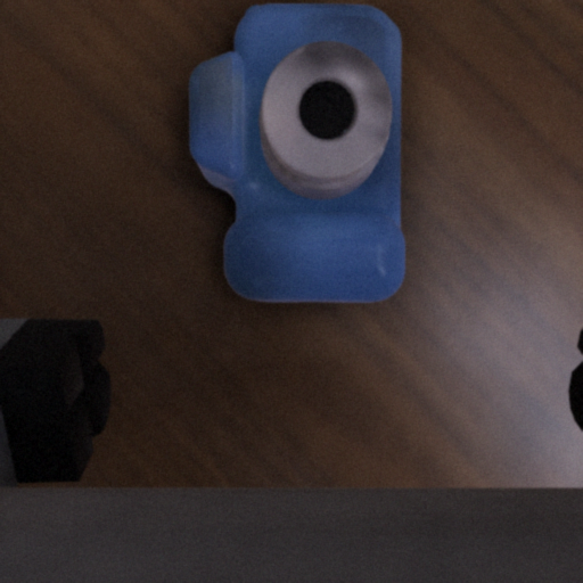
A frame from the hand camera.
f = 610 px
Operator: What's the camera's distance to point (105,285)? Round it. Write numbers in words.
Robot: Seventeen centimetres
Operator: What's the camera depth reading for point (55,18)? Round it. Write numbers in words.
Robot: Seventeen centimetres
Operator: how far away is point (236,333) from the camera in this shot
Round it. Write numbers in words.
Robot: Seventeen centimetres
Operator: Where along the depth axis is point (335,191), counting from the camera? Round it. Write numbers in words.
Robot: Fourteen centimetres
